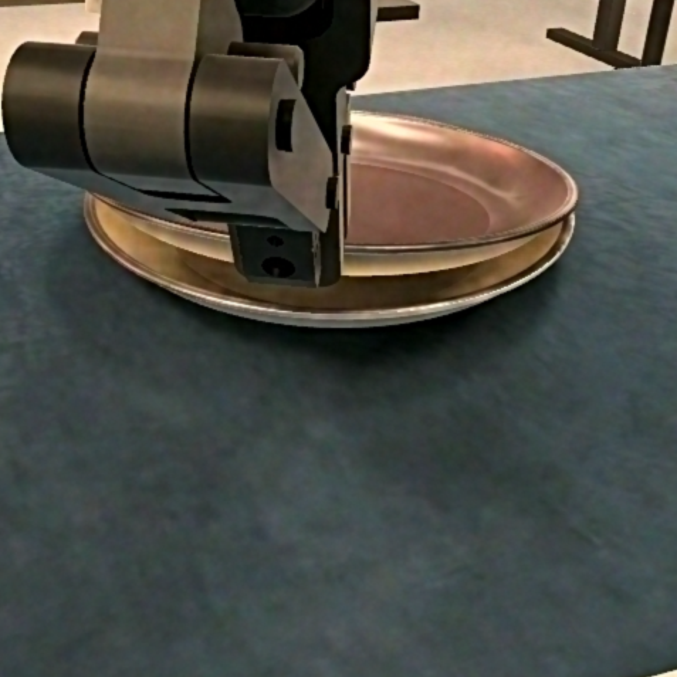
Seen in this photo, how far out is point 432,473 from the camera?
17.4 cm

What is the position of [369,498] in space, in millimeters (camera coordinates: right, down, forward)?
(6, 30, 168)

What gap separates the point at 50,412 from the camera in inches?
7.34

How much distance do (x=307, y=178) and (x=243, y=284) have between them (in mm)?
126

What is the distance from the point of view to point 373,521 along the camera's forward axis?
163mm

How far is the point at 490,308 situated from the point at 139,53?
0.161 metres

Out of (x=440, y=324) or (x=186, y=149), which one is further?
(x=440, y=324)

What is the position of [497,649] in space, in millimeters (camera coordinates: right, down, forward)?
(25, 49, 142)

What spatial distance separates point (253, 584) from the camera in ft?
0.495

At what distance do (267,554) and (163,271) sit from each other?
0.317 feet

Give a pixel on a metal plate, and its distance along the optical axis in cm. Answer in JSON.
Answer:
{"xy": [420, 183], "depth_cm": 27.2}

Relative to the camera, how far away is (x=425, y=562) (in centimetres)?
15.6

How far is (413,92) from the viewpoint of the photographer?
14.61 inches

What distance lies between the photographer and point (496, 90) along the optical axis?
1.242 ft

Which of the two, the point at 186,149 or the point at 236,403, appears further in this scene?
the point at 236,403

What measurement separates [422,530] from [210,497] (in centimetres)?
4.0

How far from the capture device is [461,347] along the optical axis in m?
0.211
